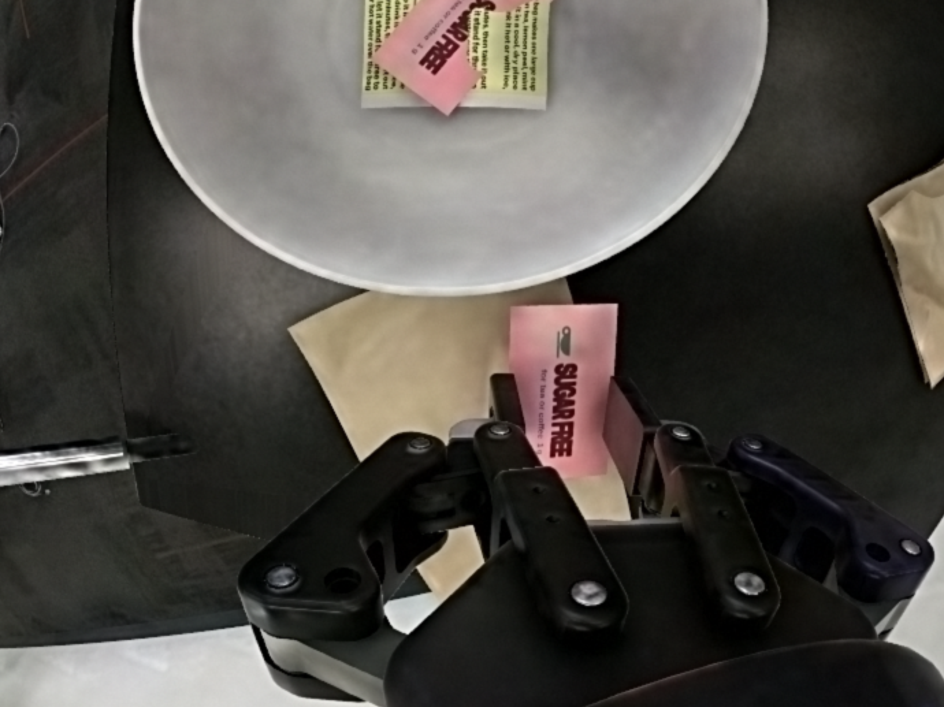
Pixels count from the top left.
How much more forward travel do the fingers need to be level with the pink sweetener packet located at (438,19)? around 3.6 centimeters
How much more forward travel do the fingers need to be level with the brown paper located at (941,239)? around 4.2 centimeters
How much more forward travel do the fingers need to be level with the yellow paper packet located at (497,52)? around 3.7 centimeters
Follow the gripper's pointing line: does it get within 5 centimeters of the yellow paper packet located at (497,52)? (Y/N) N
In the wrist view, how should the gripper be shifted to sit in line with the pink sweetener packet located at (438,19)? left by 3.9 centimeters, up by 12.6 centimeters
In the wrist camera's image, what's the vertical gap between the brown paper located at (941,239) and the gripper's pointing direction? up by 6.8 centimeters
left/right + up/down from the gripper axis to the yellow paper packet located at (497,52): left by 1.9 centimeters, up by 11.3 centimeters
